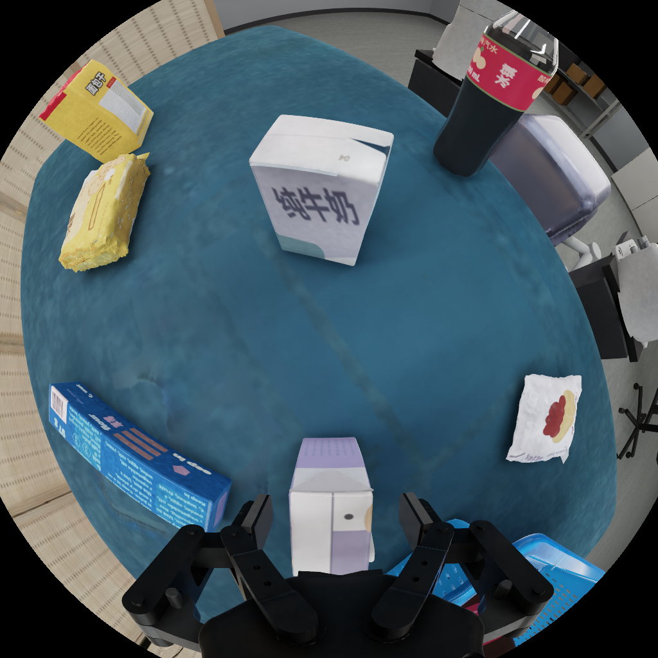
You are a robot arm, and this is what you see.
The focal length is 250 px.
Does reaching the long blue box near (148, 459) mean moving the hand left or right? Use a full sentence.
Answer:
The long blue box near (148, 459) is positioned to the gripper's left.
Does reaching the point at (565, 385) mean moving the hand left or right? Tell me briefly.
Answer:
The point at (565, 385) is positioned to the gripper's right.
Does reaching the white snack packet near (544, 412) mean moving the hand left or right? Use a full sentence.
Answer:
The white snack packet near (544, 412) is positioned to the gripper's right.
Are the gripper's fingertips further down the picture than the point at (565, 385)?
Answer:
Yes.
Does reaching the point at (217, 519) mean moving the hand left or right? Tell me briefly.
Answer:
The point at (217, 519) is positioned to the gripper's left.
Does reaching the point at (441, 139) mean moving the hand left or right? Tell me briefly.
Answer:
The point at (441, 139) is positioned to the gripper's right.
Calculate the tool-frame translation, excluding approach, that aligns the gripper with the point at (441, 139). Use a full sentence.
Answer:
The gripper should go 4.3 inches to the right and 12.0 inches up.
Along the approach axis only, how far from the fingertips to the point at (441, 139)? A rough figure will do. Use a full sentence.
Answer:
The along-axis distance from the fingertips to the point at (441, 139) works out to 1 inch.
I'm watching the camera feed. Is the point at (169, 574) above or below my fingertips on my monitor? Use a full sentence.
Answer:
In the 2D image, the point at (169, 574) is below the fingertips.
